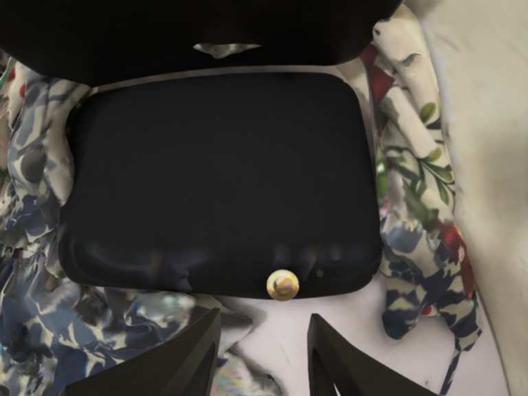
lateral/vertical alignment correction for the black case seen at (148, 157)
A. right by 8.2 centimeters, down by 6.1 centimeters
B. left by 8.2 centimeters, down by 6.1 centimeters
C. left by 8.2 centimeters, up by 6.1 centimeters
D. right by 8.2 centimeters, up by 6.1 centimeters
C
I'm trying to aim at pixel (275, 393) — tell me the sideways and up/down shift.
A. right by 0.6 centimeters, down by 8.0 centimeters
B. right by 0.6 centimeters, up by 8.0 centimeters
A
Which way, up or down in its own camera frame, should the end effector shift to point directly at pixel (311, 212)?
A. down
B. up
B
Break down the path from the hand to pixel (269, 172) into its three gripper-frame parts.
A. right by 0.1 centimeters, up by 5.0 centimeters, forward by 7.6 centimeters
B. right by 0.1 centimeters, down by 5.0 centimeters, forward by 7.6 centimeters
A
In the left-right direction, how far is the blue floral offcut seen at (412, 262) from the fingers?
A. left by 9.4 centimeters
B. right by 9.4 centimeters
B
Pixel (311, 212): left or right of the hand?
A. left
B. right
B
